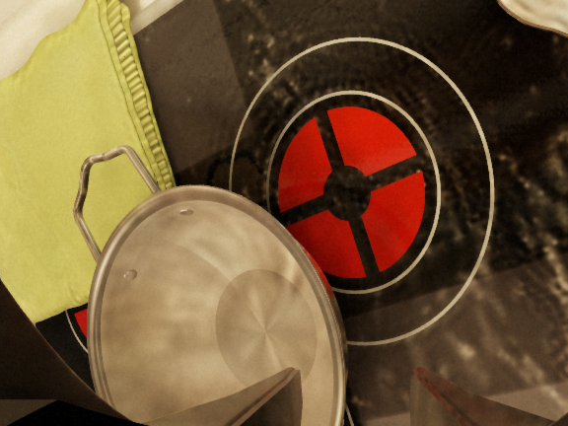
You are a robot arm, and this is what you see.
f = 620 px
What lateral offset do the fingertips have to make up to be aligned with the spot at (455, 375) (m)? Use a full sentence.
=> In the left-right direction, the spot at (455, 375) is displaced from the claw by 0.027m to the right.
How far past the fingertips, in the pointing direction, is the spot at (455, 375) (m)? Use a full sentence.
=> In the gripper's forward direction, the gap from the tips to the spot at (455, 375) measures 0.024m.
